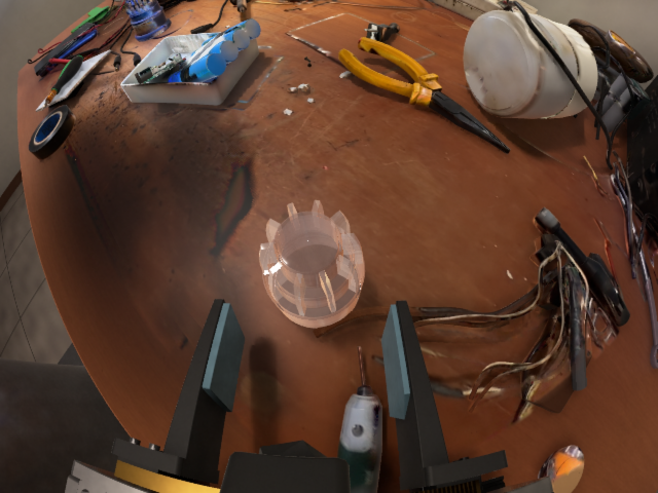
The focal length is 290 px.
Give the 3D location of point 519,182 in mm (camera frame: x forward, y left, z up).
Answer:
(186, -144, 48)

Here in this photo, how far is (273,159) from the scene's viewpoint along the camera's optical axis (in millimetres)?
191

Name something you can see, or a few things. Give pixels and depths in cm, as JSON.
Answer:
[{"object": "yellow pliers", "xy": [428, 91], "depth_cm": 19.8}, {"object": "blue battery pack", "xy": [193, 71], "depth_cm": 18.3}, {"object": "white round lamp", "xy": [526, 76], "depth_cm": 14.4}, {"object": "clear plastic cap", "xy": [317, 272], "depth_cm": 9.6}]

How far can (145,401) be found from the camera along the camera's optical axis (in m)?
0.136

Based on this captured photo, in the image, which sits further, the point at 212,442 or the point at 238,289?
the point at 238,289

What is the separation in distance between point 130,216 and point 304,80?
0.177 m

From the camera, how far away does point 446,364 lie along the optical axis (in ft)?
0.474

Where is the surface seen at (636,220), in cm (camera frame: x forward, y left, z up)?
(17.6, -30.7, 2.6)

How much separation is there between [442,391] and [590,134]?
30.8 centimetres

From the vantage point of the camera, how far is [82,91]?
0.246 m

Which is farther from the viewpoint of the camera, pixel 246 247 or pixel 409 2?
pixel 409 2

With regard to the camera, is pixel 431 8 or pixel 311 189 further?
pixel 431 8

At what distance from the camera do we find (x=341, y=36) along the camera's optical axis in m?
0.249

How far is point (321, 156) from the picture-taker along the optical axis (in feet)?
0.629

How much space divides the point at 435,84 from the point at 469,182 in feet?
0.289

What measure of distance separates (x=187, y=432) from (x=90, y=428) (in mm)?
229

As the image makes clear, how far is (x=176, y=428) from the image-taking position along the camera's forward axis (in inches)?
2.86

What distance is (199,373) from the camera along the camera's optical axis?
0.291 ft
